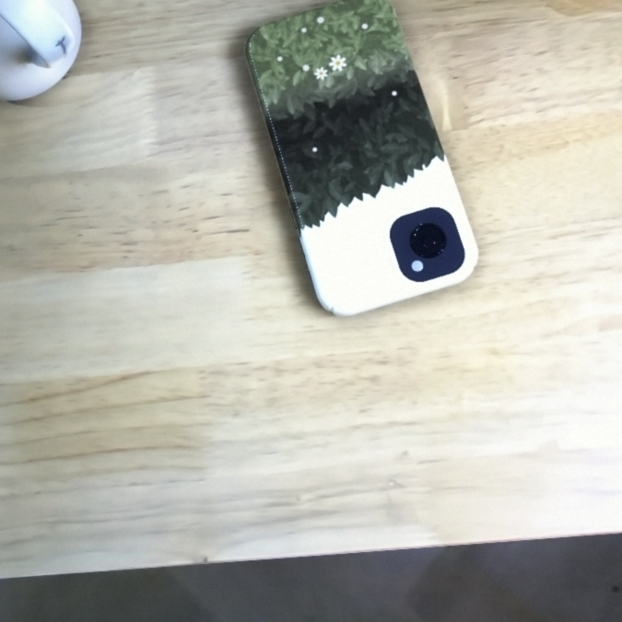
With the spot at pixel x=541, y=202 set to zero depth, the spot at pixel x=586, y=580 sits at 23.6in.
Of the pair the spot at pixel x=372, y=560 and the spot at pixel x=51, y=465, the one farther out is the spot at pixel x=372, y=560.
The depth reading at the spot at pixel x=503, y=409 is 12.7in.
